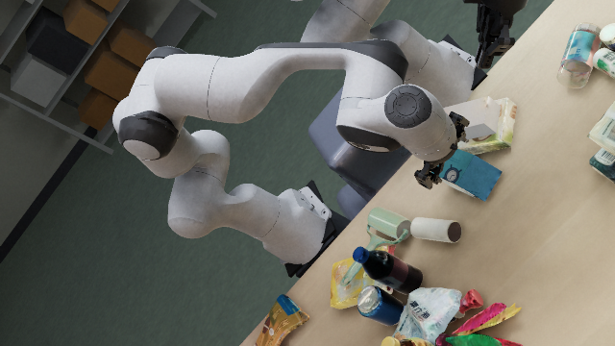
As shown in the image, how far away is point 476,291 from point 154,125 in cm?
65.4

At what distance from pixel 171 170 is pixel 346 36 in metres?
0.44

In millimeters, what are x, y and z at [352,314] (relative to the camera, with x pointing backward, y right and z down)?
(-1590, 97, 307)

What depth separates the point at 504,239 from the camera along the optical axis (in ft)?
4.52

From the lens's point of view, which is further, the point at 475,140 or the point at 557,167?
the point at 475,140

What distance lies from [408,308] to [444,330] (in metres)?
0.09

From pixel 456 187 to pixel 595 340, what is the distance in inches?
16.92

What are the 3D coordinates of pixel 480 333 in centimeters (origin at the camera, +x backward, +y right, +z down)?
(-132.7, 31.4, 28.9)

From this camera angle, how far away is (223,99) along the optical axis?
1.20m

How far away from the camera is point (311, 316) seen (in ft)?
5.52

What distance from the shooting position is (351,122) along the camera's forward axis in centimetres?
118.1

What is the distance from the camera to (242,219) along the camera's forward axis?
5.424 ft

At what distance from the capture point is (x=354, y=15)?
1.43m

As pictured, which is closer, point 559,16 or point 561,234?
point 561,234

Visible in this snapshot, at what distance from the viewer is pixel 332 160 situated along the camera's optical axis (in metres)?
1.84

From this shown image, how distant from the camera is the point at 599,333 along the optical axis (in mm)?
1164

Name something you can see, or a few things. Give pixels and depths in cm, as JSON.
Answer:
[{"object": "clear plastic jar", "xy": [572, 66], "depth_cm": 136.8}, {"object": "white paper roll", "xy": [429, 225], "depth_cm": 147.6}, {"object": "colourful feather shuttlecock", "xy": [466, 329], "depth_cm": 131.9}, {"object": "orange snack bag", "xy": [273, 332], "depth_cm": 171.5}]

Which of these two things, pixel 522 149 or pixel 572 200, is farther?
pixel 522 149
